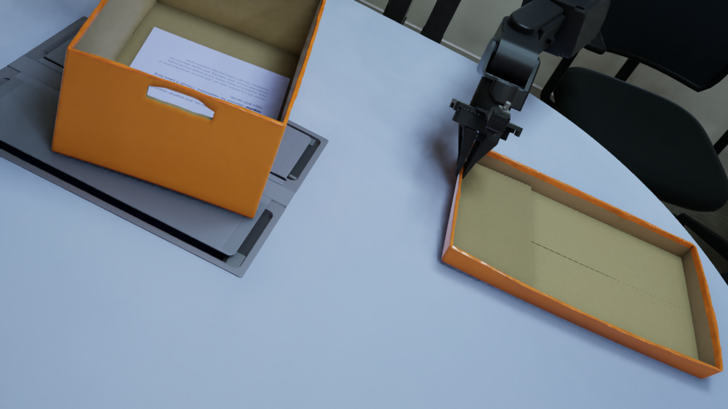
Seen from the camera, the orange box lid at <657, 311> lies at a depth of 1.081 metres.
Taking depth into account, point <645, 374> and the orange box lid at <657, 311> are 0.132 metres apart.
The distance between the lens and point <645, 374> is 0.982 metres.
Taking depth into account, point <595, 65> and point <611, 326> are 2.078 metres apart.
Point <78, 51> and point <671, 343> sit about 0.848 metres from each other.
Point <671, 343> is at a depth of 1.041 metres.
From the viewpoint of this photo, point <588, 81> is 2.130 metres away.
